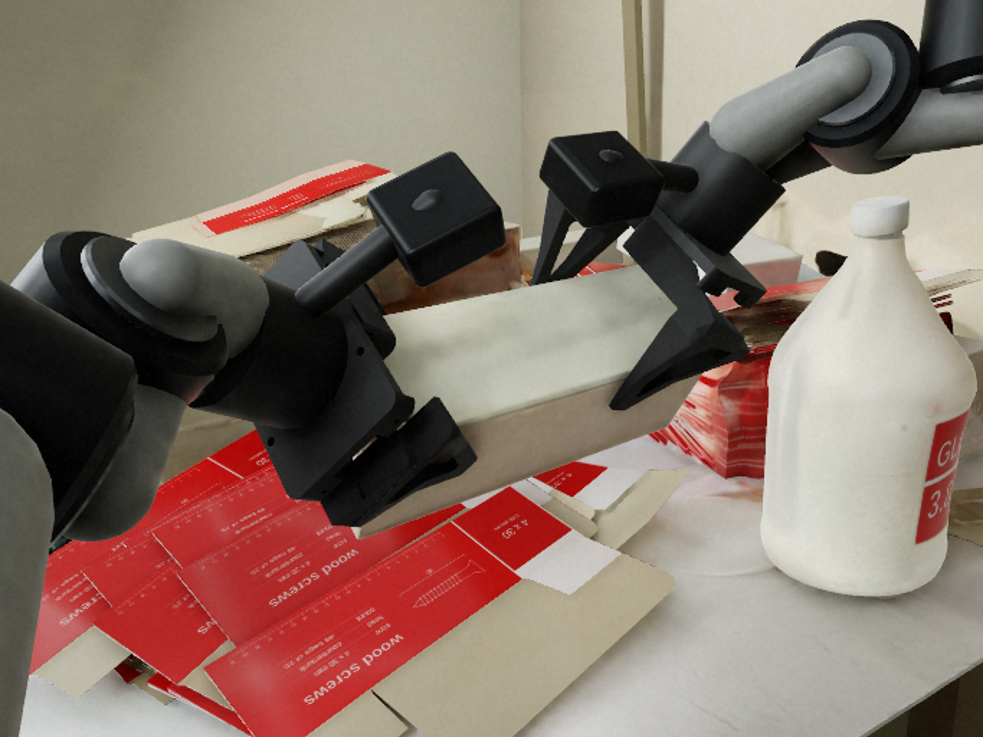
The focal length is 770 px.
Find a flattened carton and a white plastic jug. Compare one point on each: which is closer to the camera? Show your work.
Flattened carton: pixel (290, 190), depth ≈ 102.2 cm
White plastic jug: pixel (887, 370), depth ≈ 54.0 cm
Compare the depths: 54.0 < 102.2
Closer: white plastic jug
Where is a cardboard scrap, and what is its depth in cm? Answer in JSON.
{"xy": [976, 510], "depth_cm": 73.0}
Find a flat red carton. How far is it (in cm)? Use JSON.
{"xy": [498, 580], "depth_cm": 64.3}
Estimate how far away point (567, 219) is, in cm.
44.3
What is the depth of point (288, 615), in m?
0.598
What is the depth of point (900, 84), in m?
0.334
